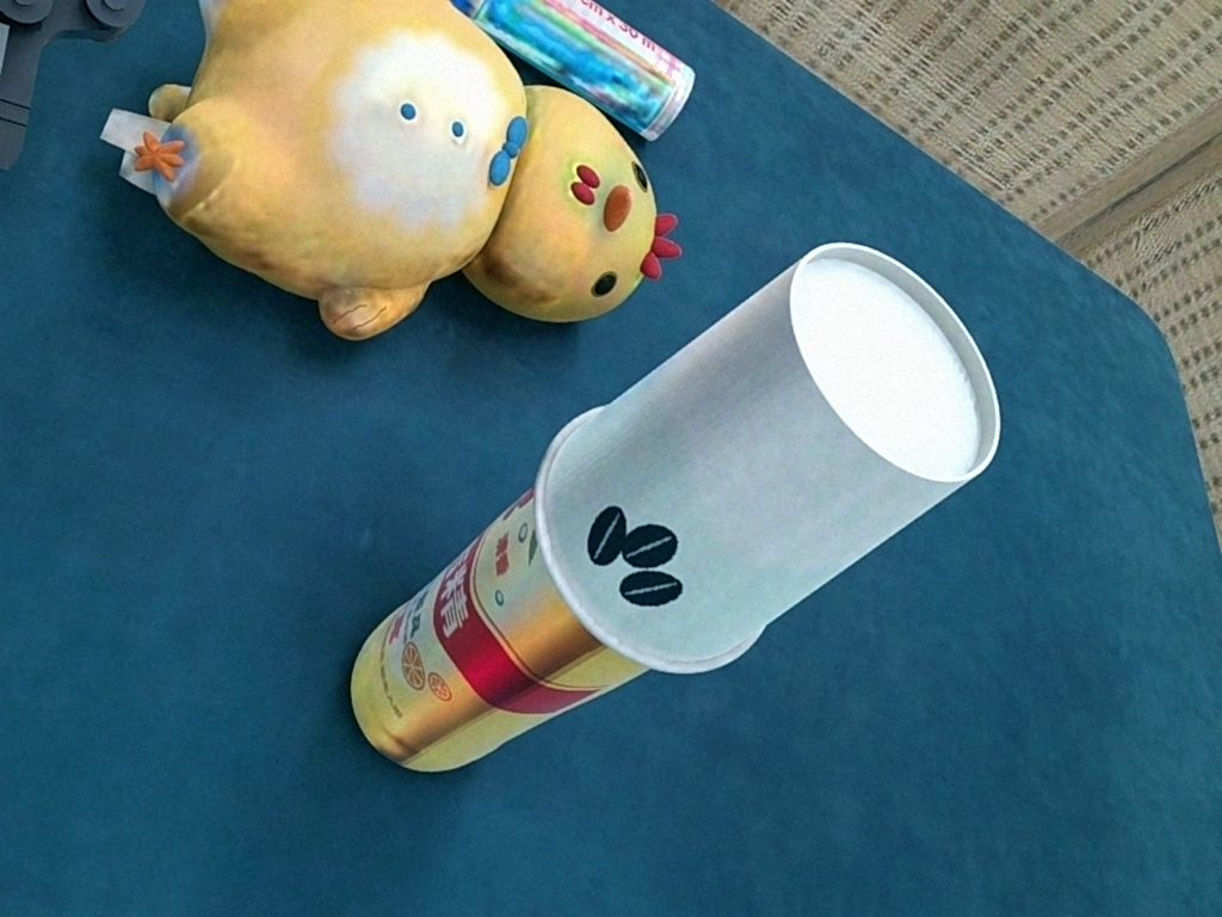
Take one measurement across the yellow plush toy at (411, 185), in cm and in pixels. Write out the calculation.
Real span ~ 17.9 cm
Edge pixels: (205, 34), (591, 317)
Span in the image = sqrt((591 - 205)**2 + (317 - 34)**2) = 479 px
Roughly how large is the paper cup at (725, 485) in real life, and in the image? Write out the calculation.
Real span ~ 10.5 cm
Edge pixels: (566, 605), (954, 314)
Span in the image = sqrt((954 - 566)**2 + (605 - 314)**2) = 485 px
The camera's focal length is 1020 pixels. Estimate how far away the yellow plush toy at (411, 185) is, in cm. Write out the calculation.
Distance = focal length * real span / span in the image = 1020 * 17.9 / 479 = 38.1 cm
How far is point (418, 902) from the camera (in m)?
0.339
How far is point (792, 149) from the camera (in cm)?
67.0
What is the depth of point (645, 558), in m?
0.215
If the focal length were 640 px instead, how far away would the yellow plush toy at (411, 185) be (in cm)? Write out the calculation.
Distance = focal length * real span / span in the image = 640 * 17.9 / 479 = 23.9 cm
